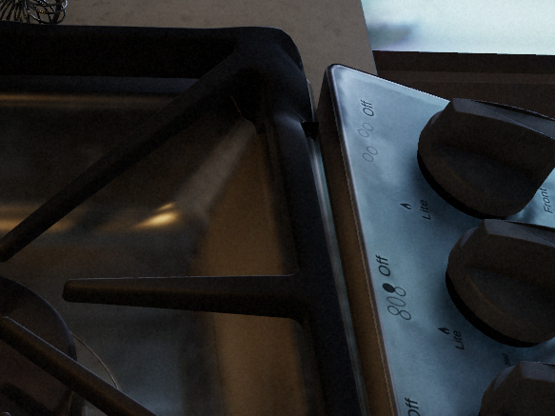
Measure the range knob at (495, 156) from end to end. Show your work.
True size ≈ 5.4 cm
Opposite edges: (436, 112), (538, 187)
Size in the image = √((538 - 436)² + (187 - 112)²) = 127 px
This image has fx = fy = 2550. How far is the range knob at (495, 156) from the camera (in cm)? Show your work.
Distance from the camera = focal length · true size / size in the image = 2550 · 5.4 / 127 = 108.4 cm
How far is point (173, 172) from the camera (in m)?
1.053
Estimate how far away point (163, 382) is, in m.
0.989
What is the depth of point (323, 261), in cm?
94.5
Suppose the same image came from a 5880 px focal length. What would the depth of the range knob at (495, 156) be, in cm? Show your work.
Distance from the camera = focal length · true size / size in the image = 5880 · 5.4 / 127 = 250.0 cm
